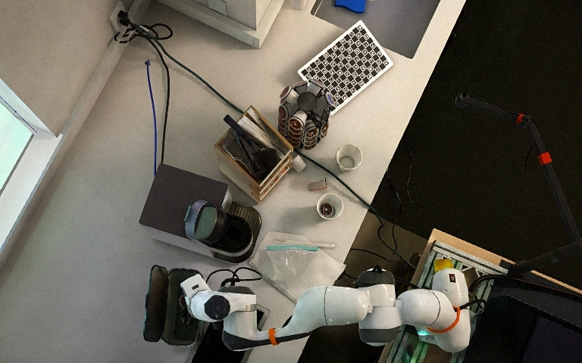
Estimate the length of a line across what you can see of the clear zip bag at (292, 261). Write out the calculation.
Real size ~ 13.9 cm
Edge pixels: (292, 245), (292, 287)
Size in the image = 287 - 245 = 42 px
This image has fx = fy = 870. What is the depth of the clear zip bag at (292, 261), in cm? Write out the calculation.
Depth = focal length * real size / size in the image = 870 * 13.9 / 42 = 287.9 cm
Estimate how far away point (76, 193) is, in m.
2.98
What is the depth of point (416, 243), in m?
3.87
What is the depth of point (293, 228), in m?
2.98
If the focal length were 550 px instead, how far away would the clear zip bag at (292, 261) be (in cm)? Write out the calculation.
Depth = focal length * real size / size in the image = 550 * 13.9 / 42 = 182.0 cm
